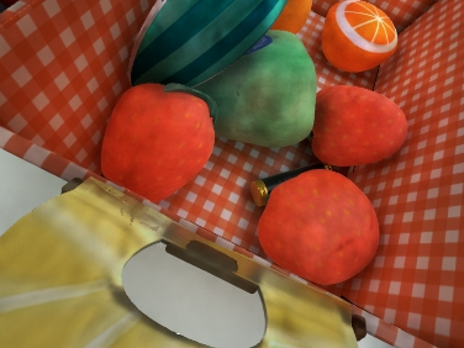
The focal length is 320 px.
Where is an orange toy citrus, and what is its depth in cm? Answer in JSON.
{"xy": [352, 40], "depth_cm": 22.2}
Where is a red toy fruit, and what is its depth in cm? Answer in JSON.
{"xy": [365, 119], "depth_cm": 17.0}
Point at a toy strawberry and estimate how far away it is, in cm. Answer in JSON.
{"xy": [306, 232], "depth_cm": 13.7}
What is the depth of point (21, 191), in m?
0.162
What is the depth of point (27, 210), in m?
0.159
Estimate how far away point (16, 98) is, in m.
0.106
